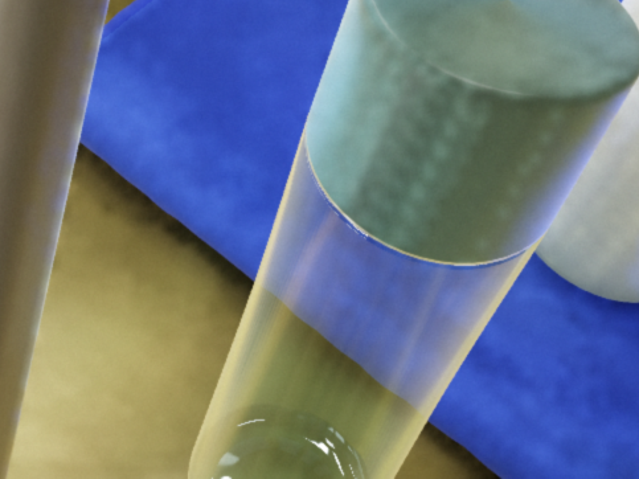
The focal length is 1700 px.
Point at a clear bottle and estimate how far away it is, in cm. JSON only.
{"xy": [327, 379], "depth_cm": 26.4}
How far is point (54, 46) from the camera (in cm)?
14.3
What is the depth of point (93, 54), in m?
0.151
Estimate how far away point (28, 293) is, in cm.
17.6
